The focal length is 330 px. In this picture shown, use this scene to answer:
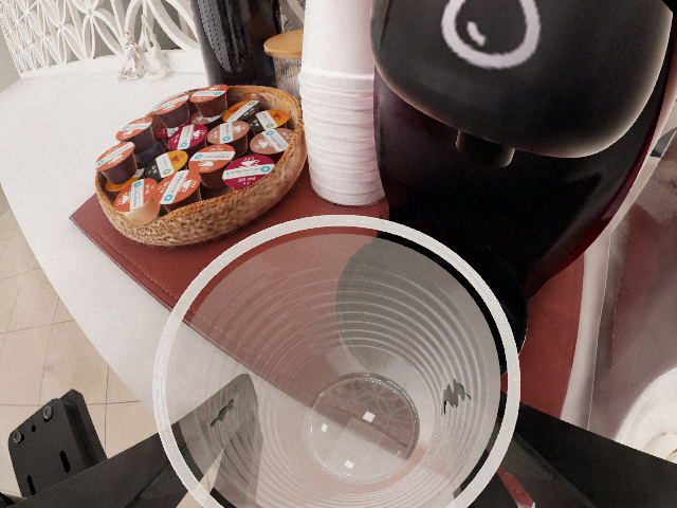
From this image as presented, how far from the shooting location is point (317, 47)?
184mm

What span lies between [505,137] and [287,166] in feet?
0.74

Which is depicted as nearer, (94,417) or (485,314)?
(485,314)

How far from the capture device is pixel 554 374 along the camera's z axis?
0.18 metres

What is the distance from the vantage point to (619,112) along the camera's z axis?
45 millimetres

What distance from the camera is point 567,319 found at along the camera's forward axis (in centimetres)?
20.0

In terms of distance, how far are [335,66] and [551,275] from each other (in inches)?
7.47

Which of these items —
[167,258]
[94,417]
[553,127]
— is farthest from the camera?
[94,417]

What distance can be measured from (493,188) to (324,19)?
0.14 m

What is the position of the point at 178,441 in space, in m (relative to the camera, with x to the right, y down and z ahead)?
(-0.032, 0.038, 0.055)

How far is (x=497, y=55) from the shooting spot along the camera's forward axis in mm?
48

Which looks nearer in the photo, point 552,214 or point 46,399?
point 552,214

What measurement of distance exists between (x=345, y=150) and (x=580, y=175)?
16.1 cm

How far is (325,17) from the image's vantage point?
168 millimetres

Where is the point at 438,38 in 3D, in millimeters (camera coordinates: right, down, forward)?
(19, -41, 53)

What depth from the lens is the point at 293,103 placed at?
0.997ft

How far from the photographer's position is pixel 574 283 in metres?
0.22
